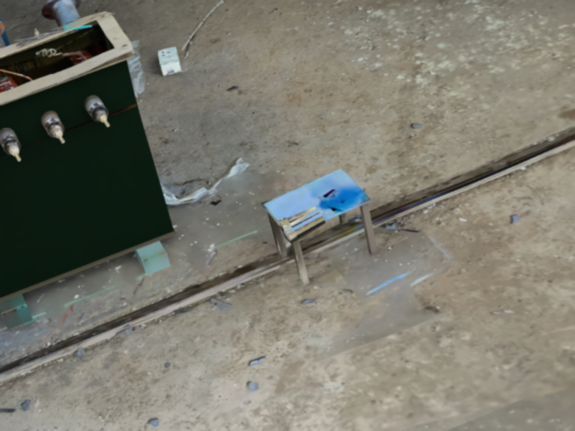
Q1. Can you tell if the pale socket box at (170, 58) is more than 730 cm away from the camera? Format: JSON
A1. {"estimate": false}

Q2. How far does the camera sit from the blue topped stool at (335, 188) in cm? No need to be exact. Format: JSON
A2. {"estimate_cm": 446}

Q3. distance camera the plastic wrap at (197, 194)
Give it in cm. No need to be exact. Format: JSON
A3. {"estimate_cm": 489}

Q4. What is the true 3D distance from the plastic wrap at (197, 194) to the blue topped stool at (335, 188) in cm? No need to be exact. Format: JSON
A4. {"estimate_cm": 59}

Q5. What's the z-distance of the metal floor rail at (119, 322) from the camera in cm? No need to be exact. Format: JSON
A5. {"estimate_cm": 448}

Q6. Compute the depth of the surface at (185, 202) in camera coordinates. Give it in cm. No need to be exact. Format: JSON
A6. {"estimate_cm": 487}

